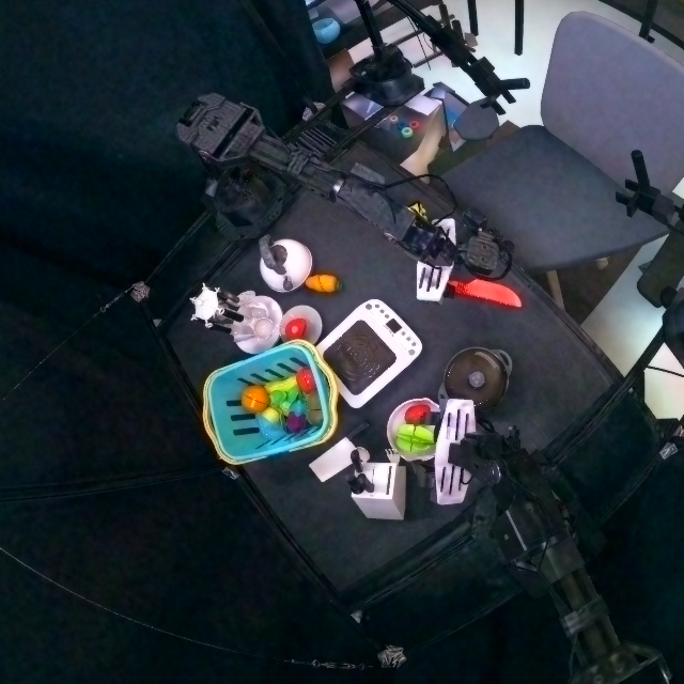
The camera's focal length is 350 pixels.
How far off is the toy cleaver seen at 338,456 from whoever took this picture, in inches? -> 27 inches.
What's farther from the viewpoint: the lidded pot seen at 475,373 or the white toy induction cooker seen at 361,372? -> The white toy induction cooker.
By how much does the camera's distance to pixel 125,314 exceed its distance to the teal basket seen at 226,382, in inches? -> 6 inches.
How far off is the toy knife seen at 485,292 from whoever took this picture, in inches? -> 25 inches.
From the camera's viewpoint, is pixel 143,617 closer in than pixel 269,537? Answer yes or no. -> Yes.
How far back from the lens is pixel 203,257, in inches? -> 35 inches.
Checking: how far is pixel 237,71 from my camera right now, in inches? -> 24 inches.
